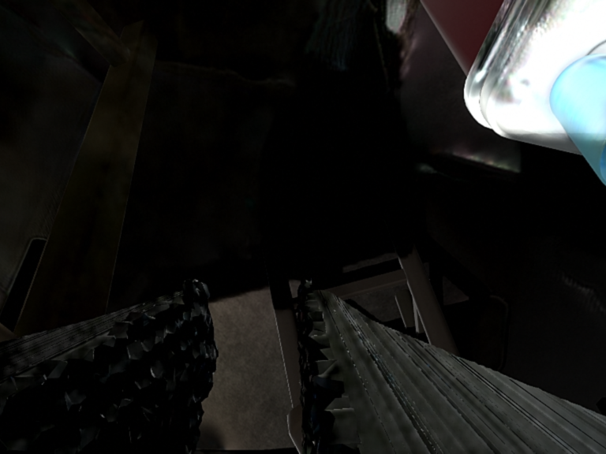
**Tell me which way, left or right, the TCP should go for the light blue plastic cup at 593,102.**
right

**How far would the fingers have to move in a straight line to touch the point at 592,53 in millimetres?**
377 mm

**Range to the light blue plastic cup in millimetres?**
323 mm

**What lateral offset separates the point at 585,111 from the gripper's fingertips in millimetres?**
right 197 mm

